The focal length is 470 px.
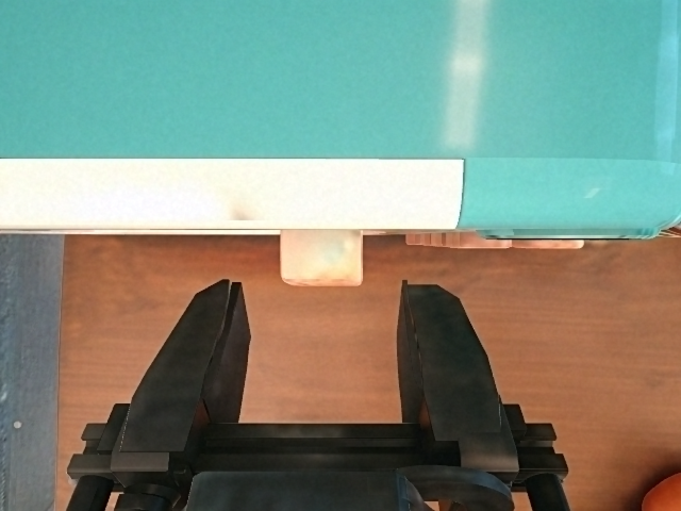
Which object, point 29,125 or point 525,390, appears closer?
point 29,125

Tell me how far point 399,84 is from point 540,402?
8.21 inches

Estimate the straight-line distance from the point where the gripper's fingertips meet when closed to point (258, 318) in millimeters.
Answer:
111

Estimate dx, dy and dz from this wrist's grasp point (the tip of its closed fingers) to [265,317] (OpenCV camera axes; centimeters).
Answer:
(-3.2, 1.6, 10.3)

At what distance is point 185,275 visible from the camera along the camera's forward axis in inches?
9.28

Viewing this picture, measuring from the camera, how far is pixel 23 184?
8.1cm

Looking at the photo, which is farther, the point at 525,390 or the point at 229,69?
the point at 525,390

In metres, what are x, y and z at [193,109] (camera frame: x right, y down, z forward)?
(-0.025, -0.025, 0.080)

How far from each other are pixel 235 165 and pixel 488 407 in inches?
2.64

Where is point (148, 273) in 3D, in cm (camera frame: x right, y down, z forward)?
(-9.7, 0.9, 23.6)

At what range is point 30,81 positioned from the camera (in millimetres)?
80

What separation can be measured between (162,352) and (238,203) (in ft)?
0.143

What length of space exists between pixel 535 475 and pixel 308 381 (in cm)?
15.6

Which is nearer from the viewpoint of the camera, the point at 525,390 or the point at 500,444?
the point at 500,444

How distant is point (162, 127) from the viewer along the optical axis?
8.0 centimetres

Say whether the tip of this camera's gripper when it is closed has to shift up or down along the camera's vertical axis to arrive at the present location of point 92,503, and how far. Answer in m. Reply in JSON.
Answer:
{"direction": "down", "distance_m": 0.032}

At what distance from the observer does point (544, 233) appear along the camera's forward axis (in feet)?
0.310

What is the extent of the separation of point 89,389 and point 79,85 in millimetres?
203

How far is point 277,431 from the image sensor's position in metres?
0.099

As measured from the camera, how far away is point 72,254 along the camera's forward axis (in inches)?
9.28

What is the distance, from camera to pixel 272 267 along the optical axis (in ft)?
0.772

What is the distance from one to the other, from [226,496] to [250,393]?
0.185 metres

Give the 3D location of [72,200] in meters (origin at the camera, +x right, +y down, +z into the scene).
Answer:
(-0.047, -0.010, 0.082)

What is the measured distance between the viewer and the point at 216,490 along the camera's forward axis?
6.1 cm

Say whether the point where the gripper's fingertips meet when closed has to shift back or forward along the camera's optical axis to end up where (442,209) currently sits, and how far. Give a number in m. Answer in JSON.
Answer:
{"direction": "back", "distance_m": 0.050}
